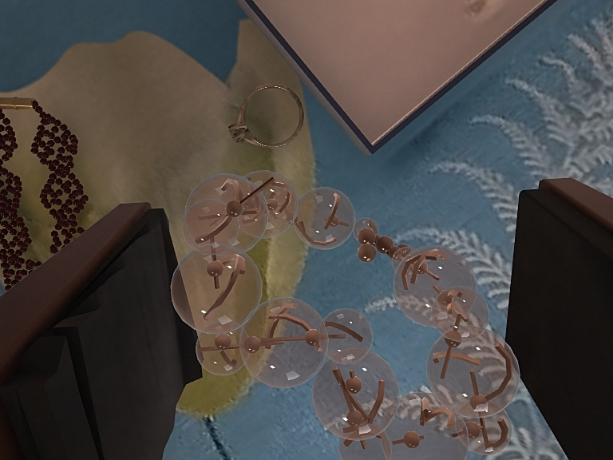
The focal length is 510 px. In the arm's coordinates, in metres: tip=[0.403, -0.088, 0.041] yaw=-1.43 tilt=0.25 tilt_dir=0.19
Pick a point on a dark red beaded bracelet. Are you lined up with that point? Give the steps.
Dark red beaded bracelet: at (18, 105)
Going straight down, the gripper lands at: (333, 211)
Offset right in the image ≈ -0.101 m
Offset up in the image ≈ 0.041 m
Image right, in the arm's axes = (cos(yaw), sin(yaw)) = (cos(-1.43), sin(-1.43)) = (0.140, -0.990)
Image up, in the arm's axes = (-sin(yaw), cos(yaw)) = (0.990, 0.140)
Move = offset right × image right + offset up × image up = -0.101 × (0.140, -0.990) + 0.041 × (0.990, 0.140) = (0.026, 0.106) m
Target = tip + move = (0.403, -0.088) + (0.026, 0.106) = (0.429, 0.018) m
Length of the move = √(0.026² + 0.106²) = 0.109 m
Lined up (within 0.02 m)? 0.109 ≥ 0.02, so no
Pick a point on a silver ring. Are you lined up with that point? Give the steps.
Silver ring: at (239, 130)
Going straight down, the gripper lands at: (333, 211)
Offset right in the image ≈ -0.029 m
Offset up in the image ≈ 0.028 m
Image right, in the arm's axes = (cos(yaw), sin(yaw)) = (cos(-1.43), sin(-1.43)) = (0.140, -0.990)
Image up, in the arm's axes = (-sin(yaw), cos(yaw)) = (0.990, 0.140)
Move = offset right × image right + offset up × image up = -0.029 × (0.140, -0.990) + 0.028 × (0.990, 0.140) = (0.024, 0.033) m
Target = tip + move = (0.403, -0.088) + (0.024, 0.033) = (0.427, -0.055) m
Length of the move = √(0.024² + 0.033²) = 0.041 m
Lined up (within 0.02 m)? 0.041 ≥ 0.02, so no
